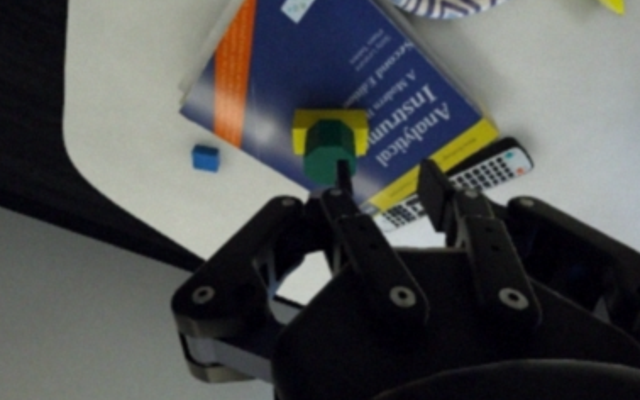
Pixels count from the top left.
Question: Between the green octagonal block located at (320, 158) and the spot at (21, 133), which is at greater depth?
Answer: spot at (21, 133)

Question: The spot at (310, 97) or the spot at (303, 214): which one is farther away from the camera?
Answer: spot at (310, 97)

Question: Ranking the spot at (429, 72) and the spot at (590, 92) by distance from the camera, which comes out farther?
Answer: spot at (590, 92)

